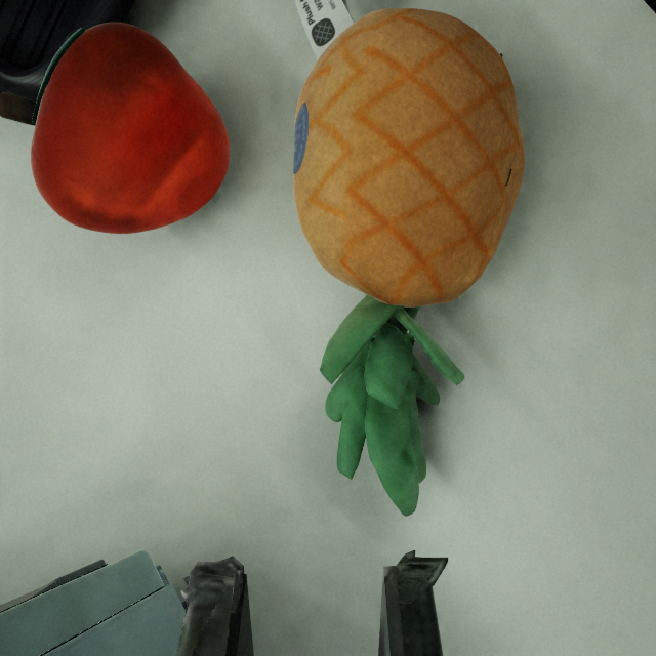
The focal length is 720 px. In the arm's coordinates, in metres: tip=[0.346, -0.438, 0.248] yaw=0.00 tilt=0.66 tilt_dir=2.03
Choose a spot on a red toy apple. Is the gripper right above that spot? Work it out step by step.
Red toy apple: at (94, 133)
Going straight down, the gripper lands at: (470, 452)
Offset right in the image ≈ -0.126 m
Offset up in the image ≈ 0.120 m
Image right, in the arm's axes = (cos(yaw), sin(yaw)) = (cos(0.00), sin(0.00)) = (1.000, 0.000)
Image up, in the arm's axes = (-sin(yaw), cos(yaw)) = (0.000, 1.000)
Move = offset right × image right + offset up × image up = -0.126 × (1.000, 0.000) + 0.120 × (0.000, 1.000) = (-0.126, 0.120) m
Target = tip + move = (0.346, -0.438) + (-0.126, 0.120) = (0.220, -0.318) m
Distance to move = √((-0.126)² + 0.120²) = 0.174 m
Lined up (within 0.02 m)? 0.174 ≥ 0.02, so no
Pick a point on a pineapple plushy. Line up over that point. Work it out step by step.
Pineapple plushy: at (394, 104)
Going straight down, the gripper lands at: (470, 452)
Offset right in the image ≈ -0.013 m
Offset up in the image ≈ 0.117 m
Image right, in the arm's axes = (cos(yaw), sin(yaw)) = (cos(0.00), sin(0.00)) = (1.000, 0.000)
Image up, in the arm's axes = (-sin(yaw), cos(yaw)) = (0.000, 1.000)
Move = offset right × image right + offset up × image up = -0.013 × (1.000, 0.000) + 0.117 × (0.000, 1.000) = (-0.013, 0.117) m
Target = tip + move = (0.346, -0.438) + (-0.013, 0.117) = (0.333, -0.321) m
Distance to move = √((-0.013)² + 0.117²) = 0.118 m
Lined up before moving (within 0.02 m)? 0.118 ≥ 0.02, so no
